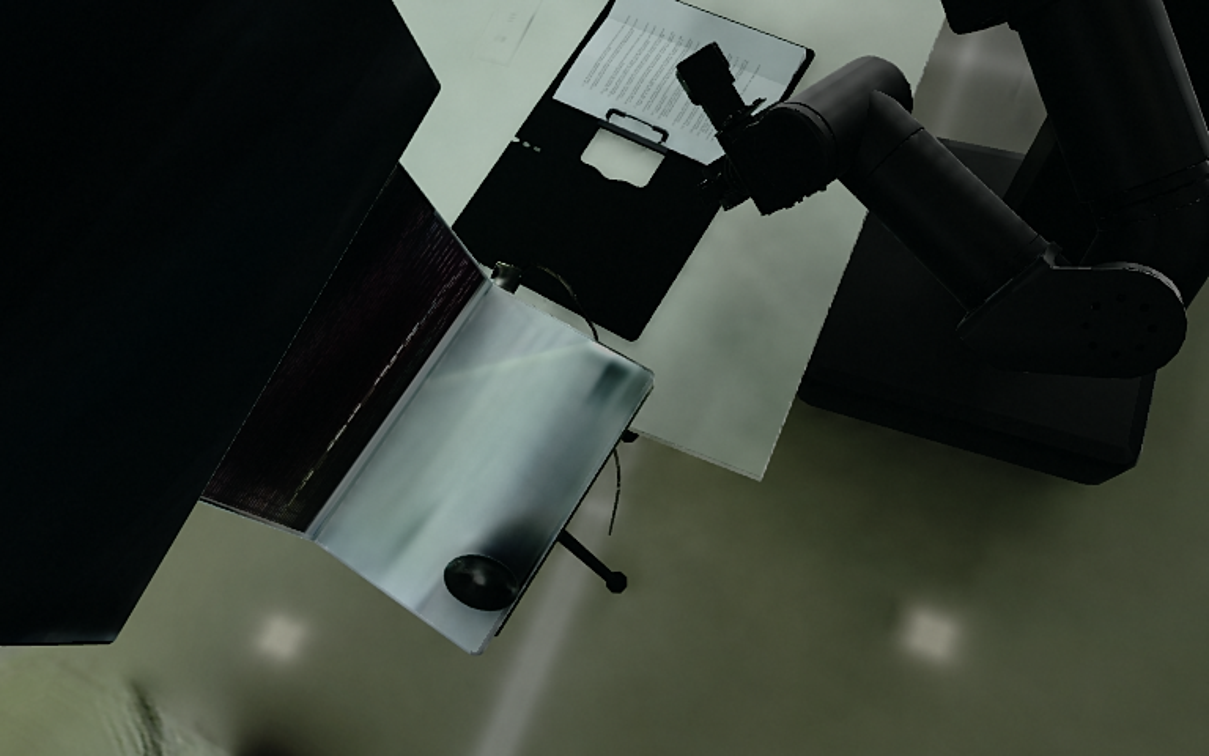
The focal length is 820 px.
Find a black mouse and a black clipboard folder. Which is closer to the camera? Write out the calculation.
Black mouse: at (488, 594), depth ≈ 83.0 cm
Black clipboard folder: at (611, 227), depth ≈ 112.7 cm
Comparison: 83.0 < 112.7
Answer: black mouse
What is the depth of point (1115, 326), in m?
0.558
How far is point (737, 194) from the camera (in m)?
0.854
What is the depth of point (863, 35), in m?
1.156
